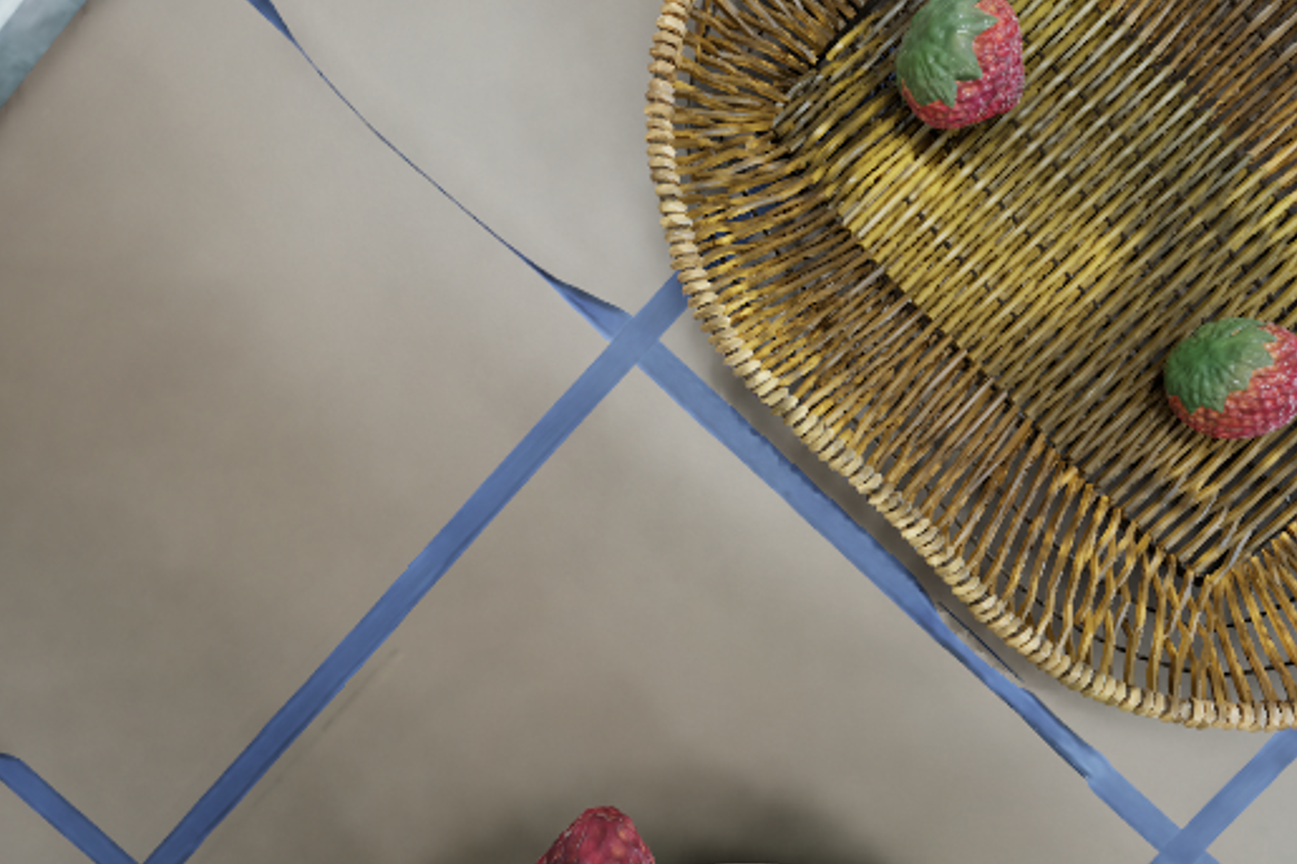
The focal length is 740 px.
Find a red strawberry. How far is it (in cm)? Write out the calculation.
Pixel: (973, 36)
Opposite edges: (894, 61), (1022, 52)
Apparent span = √((1022 - 894)² + (61 - 52)²) = 128 px
Real span ≈ 3.1 cm
Distance from the camera = focal length × real span / apparent span = 740 × 3.1 / 128 = 17.9 cm
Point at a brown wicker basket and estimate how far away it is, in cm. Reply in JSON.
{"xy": [910, 185], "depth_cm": 21.5}
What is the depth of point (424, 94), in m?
0.22
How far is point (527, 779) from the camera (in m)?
0.24
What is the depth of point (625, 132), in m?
0.22
